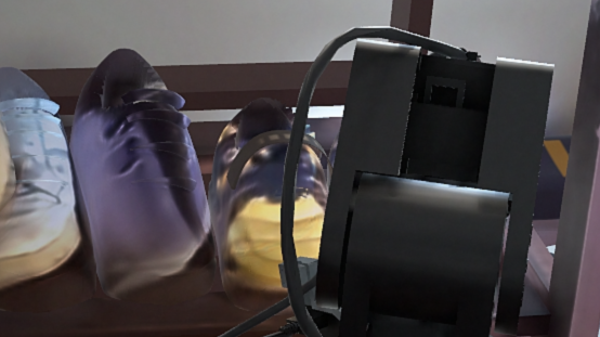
The depth at the purple sneaker @ (146, 225) is 1.5 m.
The camera's distance to the spot at (56, 75) comes out to 1.8 m.
The vector from the spot at (156, 224) to the spot at (303, 221) has a length of 0.1 m.
The spot at (112, 183) lies at roughly 1.5 m from the camera.
Of the spot at (156, 224) and the spot at (370, 277), the shallower in depth is the spot at (370, 277).
The estimated distance from the spot at (9, 144) to the purple sneaker @ (146, 225) is 0.1 m.
The 3D distance between the spot at (112, 183) and the spot at (56, 75) comes to 0.3 m.
The distance between the lens and the spot at (9, 144) is 1.5 m.
